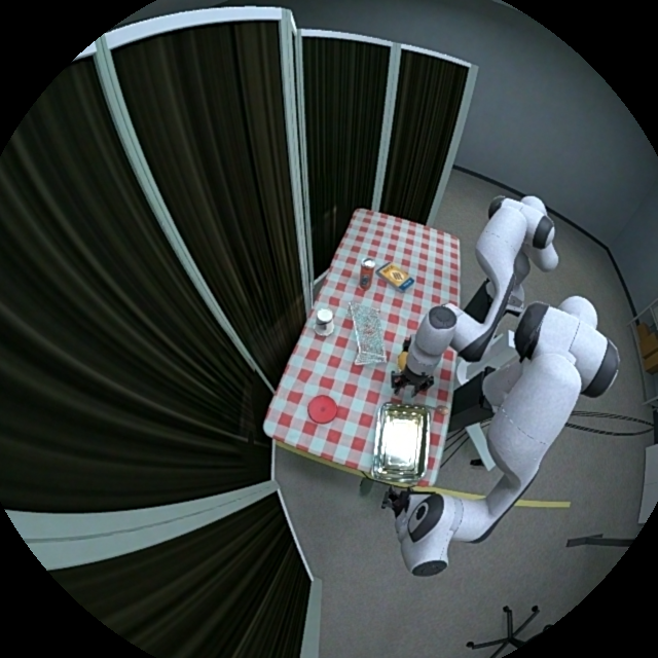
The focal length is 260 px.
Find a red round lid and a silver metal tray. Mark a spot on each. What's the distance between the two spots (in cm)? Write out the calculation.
Red round lid: pixel (322, 411), depth ≈ 79.5 cm
Silver metal tray: pixel (411, 450), depth ≈ 73.7 cm
Offset in the image plane ≈ 31.8 cm
Depth offset = 79.5 − 73.7 = 5.8 cm
Total distance = √(offset in the image plane² + depth offset²) = √(31.8² + 5.8²) = 32.3 cm
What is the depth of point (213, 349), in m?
0.65
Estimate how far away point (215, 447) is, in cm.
61.1
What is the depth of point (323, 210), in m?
1.45
